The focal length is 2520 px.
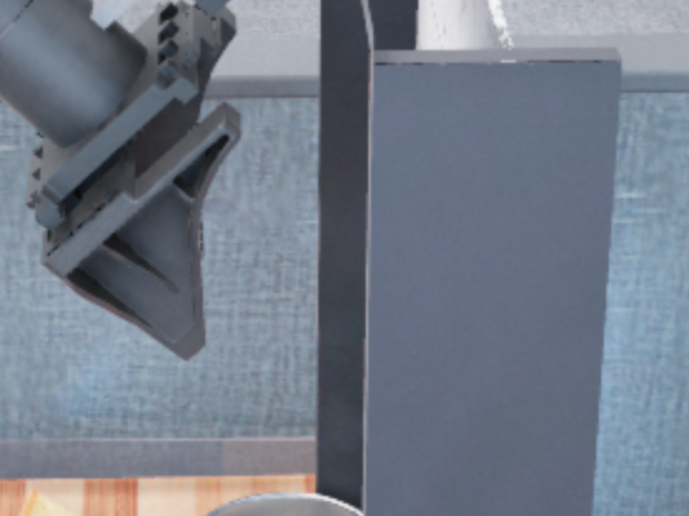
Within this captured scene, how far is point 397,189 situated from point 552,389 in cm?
10.0

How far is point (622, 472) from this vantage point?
148.7 centimetres

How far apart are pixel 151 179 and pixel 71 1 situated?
8.1 centimetres

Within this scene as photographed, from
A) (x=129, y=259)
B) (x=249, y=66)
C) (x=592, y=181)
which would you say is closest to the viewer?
(x=592, y=181)

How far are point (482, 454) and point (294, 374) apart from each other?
1.720 feet

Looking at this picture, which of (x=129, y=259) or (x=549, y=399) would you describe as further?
(x=129, y=259)

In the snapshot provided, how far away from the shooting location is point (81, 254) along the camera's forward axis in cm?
102.7

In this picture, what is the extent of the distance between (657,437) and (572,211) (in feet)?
2.027

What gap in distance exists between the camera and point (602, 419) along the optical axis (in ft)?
4.820

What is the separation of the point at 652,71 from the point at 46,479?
0.401 metres

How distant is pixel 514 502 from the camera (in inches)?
36.82

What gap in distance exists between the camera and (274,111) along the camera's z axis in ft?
4.478

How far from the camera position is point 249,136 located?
4.498 feet

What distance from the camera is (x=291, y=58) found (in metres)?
1.373

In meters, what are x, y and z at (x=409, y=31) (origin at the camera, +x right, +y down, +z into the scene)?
(0.031, -0.109, 1.209)

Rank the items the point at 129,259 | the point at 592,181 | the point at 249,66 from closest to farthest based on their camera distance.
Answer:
the point at 592,181, the point at 129,259, the point at 249,66

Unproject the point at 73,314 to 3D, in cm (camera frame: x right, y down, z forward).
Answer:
(-15.2, 3.2, 141.6)

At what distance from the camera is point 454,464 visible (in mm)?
926

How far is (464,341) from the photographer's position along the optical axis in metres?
0.902

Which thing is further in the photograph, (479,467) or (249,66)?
(249,66)

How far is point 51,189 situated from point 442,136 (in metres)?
0.235

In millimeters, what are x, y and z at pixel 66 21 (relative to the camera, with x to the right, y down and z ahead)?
(-113, -97, 1024)
